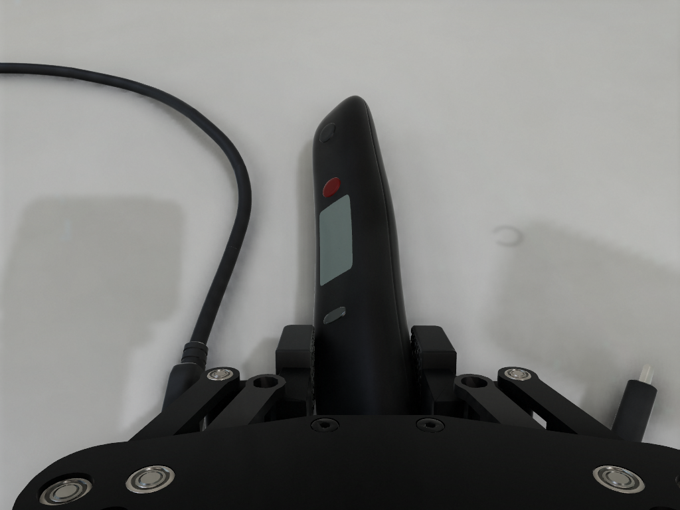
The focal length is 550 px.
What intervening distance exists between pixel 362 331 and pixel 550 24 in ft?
0.712

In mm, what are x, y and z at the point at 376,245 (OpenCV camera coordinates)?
(10, -2, 143)

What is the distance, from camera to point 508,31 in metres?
0.264

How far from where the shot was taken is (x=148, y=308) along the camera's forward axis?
0.536ft

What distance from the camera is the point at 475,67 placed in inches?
9.64

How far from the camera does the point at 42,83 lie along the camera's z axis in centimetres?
23.8

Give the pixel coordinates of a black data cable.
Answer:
(190,374)

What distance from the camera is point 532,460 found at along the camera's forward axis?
0.074 m

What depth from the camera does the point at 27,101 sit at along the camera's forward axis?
22.9 cm

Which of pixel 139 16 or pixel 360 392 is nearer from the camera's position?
pixel 360 392

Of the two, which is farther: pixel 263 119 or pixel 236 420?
pixel 263 119

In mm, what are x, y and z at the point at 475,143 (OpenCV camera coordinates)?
(52, -43, 211)

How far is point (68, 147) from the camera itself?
210 millimetres

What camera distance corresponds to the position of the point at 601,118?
0.725 feet

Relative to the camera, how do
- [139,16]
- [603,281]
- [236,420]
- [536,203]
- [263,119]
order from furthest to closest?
[139,16] → [263,119] → [536,203] → [603,281] → [236,420]

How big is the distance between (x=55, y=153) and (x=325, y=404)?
15.3 centimetres

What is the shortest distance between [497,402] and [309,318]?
7.3 centimetres

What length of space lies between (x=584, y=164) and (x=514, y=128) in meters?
0.030
